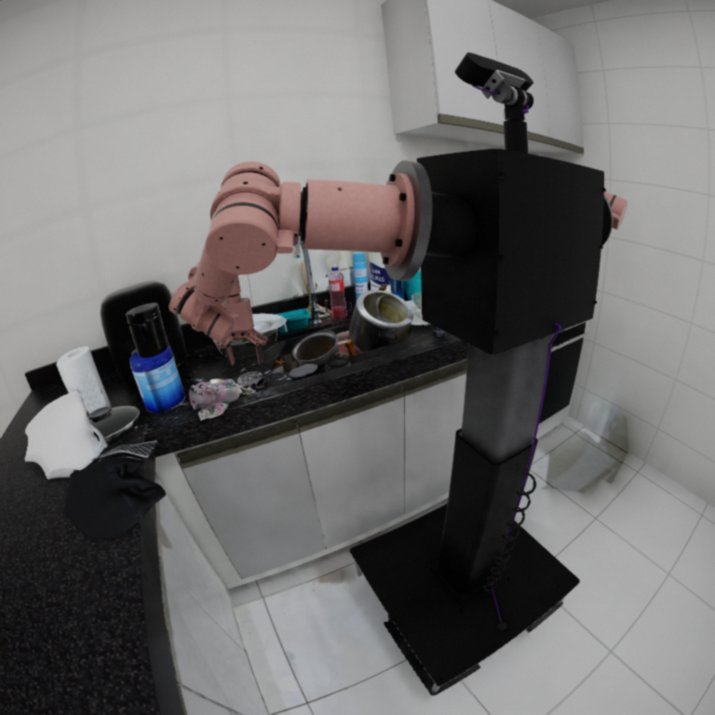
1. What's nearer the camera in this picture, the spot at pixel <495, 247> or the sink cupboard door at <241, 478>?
the spot at pixel <495, 247>
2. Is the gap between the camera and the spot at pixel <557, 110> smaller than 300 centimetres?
yes
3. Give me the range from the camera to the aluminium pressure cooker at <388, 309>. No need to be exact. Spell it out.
one hundred thirty-one centimetres
